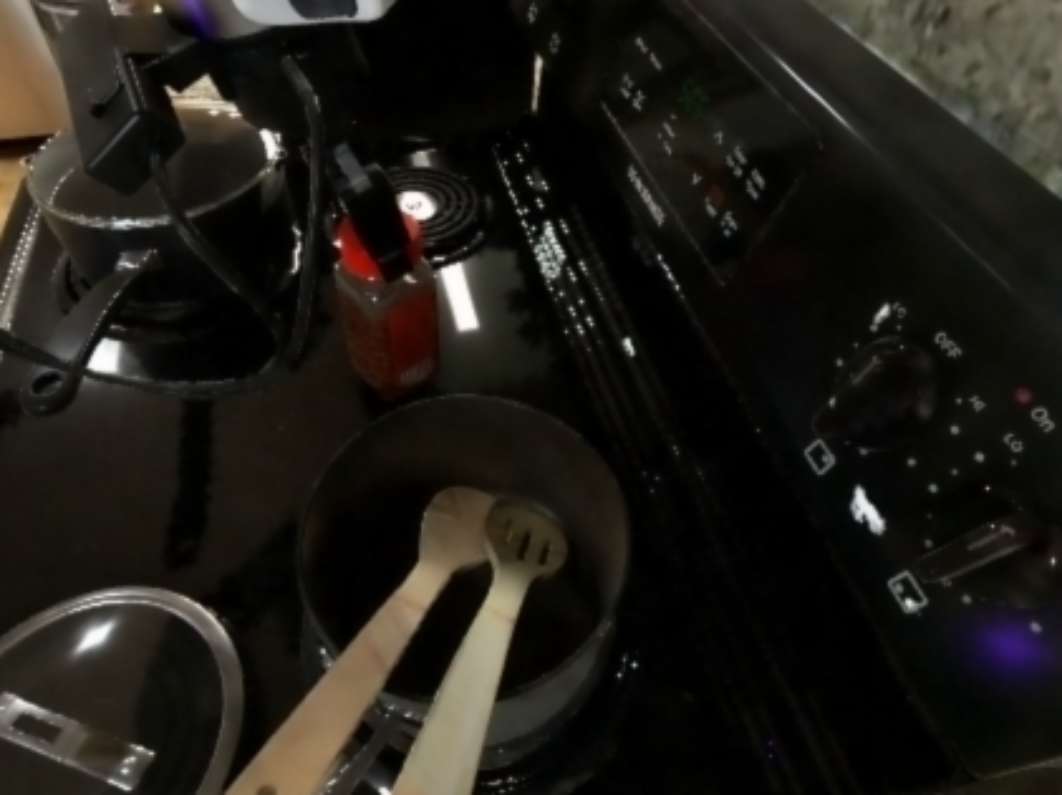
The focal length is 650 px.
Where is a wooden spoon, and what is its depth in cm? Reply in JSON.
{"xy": [301, 750], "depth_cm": 23.6}
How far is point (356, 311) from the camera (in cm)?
48.0
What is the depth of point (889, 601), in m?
0.297
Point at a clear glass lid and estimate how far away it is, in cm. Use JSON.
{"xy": [119, 725], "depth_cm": 35.8}
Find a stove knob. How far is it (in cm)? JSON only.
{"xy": [881, 420], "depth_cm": 29.0}
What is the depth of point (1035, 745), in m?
0.243
